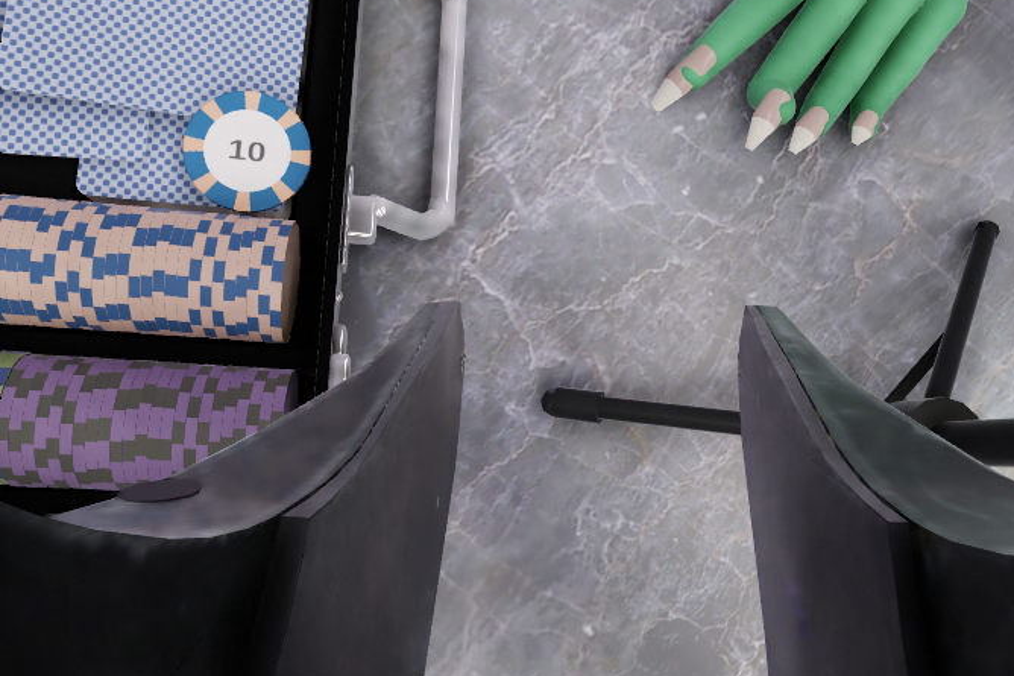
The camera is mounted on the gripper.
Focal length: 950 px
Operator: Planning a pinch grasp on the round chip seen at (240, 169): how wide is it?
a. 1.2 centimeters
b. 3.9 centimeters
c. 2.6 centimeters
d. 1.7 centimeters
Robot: b
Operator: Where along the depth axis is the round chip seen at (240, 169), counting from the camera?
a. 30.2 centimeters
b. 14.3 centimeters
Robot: a
